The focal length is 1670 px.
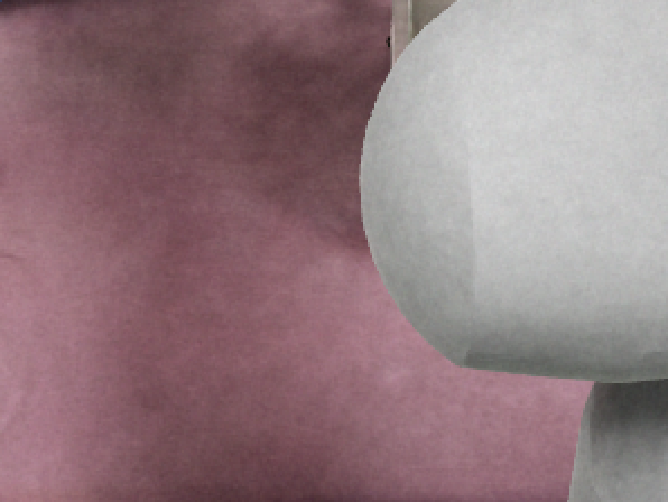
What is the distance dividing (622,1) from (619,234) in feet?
0.183

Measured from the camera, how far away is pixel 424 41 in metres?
0.434

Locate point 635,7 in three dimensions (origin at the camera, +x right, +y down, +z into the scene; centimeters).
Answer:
(7.2, -5.8, 39.5)

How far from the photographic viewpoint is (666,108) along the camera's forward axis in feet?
1.294

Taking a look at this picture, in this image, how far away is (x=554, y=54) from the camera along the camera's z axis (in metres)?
0.403

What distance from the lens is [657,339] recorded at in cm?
41.9

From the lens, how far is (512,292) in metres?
0.411

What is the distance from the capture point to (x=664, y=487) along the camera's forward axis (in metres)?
0.513

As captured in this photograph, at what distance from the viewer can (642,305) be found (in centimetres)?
41.1

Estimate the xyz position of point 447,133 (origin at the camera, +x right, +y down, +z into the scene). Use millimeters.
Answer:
(28, -29, 409)

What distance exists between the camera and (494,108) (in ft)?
1.330

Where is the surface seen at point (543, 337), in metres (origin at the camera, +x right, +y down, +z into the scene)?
(0.053, 0.022, 0.420)

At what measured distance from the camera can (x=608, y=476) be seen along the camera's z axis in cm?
53.0
